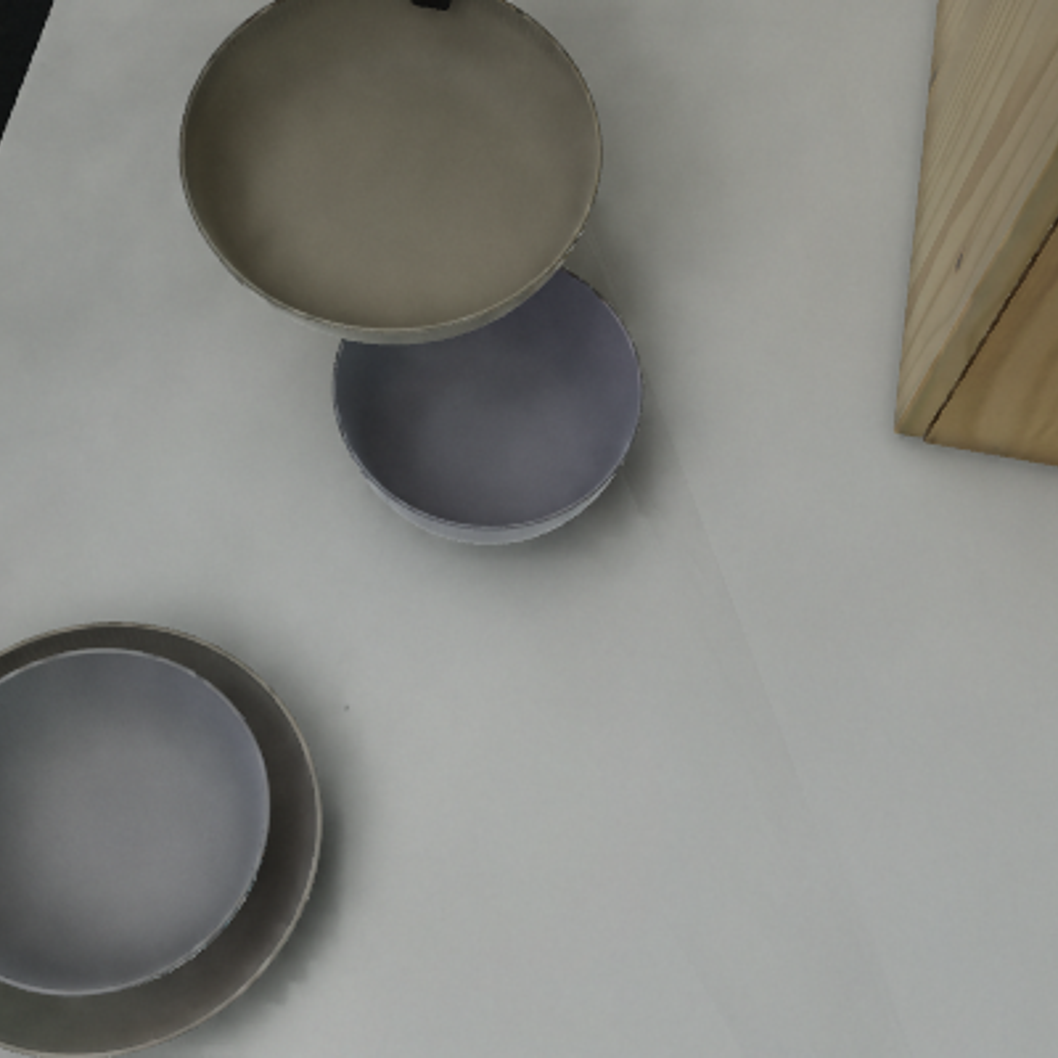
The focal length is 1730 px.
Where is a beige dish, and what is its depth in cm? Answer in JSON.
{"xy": [490, 175], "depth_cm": 95.0}
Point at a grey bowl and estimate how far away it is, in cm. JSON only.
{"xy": [136, 805], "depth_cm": 90.6}
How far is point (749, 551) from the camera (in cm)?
100.6
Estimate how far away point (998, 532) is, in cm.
102.9
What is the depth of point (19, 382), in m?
0.988
